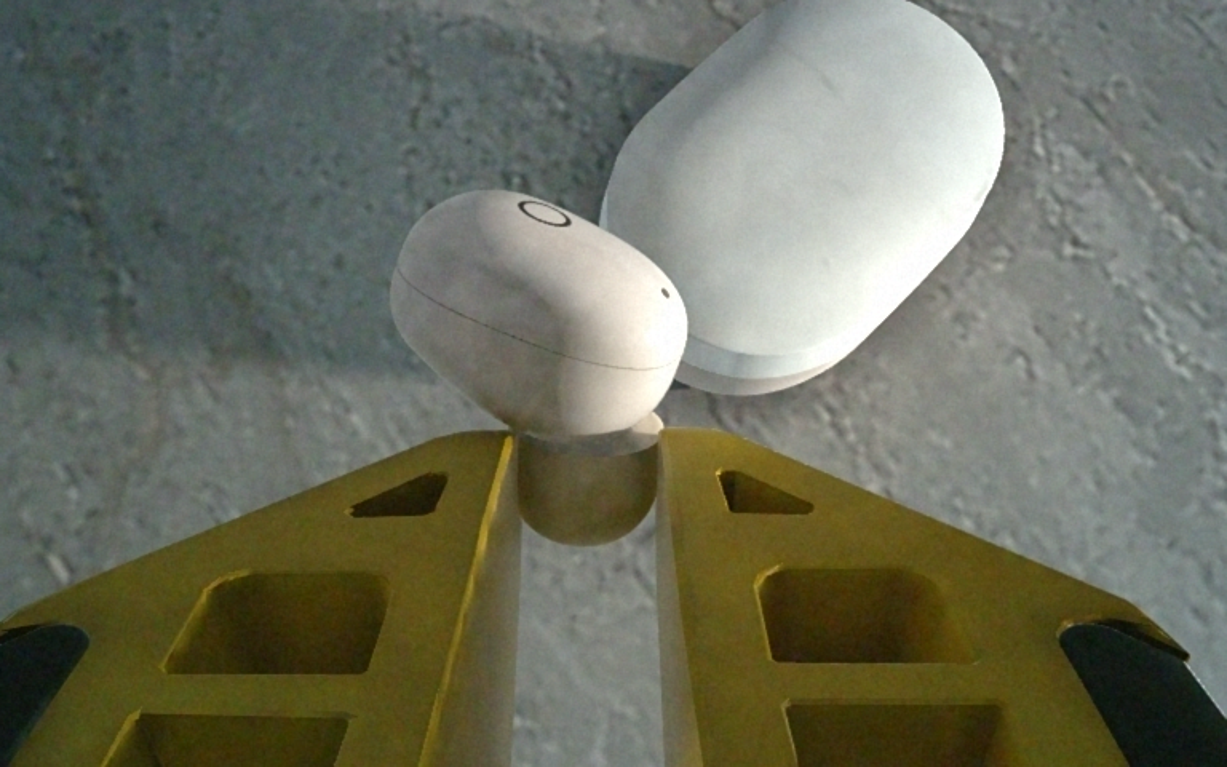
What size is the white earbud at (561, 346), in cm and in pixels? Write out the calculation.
Real span ~ 2.6 cm
Endpoints: (461, 194), (656, 491)
Apparent span = sqrt((656 - 461)**2 + (491 - 194)**2) = 355 px
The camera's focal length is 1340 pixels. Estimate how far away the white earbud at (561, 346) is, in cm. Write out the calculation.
Depth = focal length * real span / apparent span = 1340 * 2.6 / 355 = 9.8 cm
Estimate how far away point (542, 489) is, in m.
0.097
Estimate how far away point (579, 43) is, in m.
0.205
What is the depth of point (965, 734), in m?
0.068
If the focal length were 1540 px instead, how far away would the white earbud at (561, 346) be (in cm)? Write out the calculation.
Depth = focal length * real span / apparent span = 1540 * 2.6 / 355 = 11.3 cm
